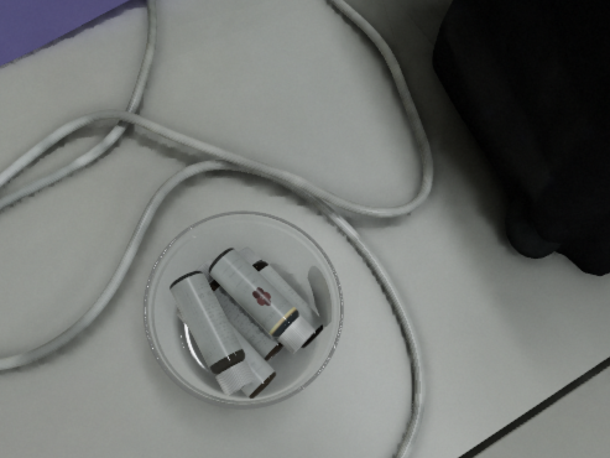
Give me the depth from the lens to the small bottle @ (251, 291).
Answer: Close to 13 in.
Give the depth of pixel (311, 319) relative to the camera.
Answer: I'd say 13 in.
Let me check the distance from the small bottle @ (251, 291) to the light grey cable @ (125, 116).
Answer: The distance is about 7 in.
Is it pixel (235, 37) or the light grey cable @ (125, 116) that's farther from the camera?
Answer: Probably pixel (235, 37).
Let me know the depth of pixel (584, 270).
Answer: I'd estimate 16 in.
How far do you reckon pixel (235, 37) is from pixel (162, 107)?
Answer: They're about 4 in apart.
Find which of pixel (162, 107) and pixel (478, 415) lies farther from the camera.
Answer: Pixel (162, 107) is the farther one.
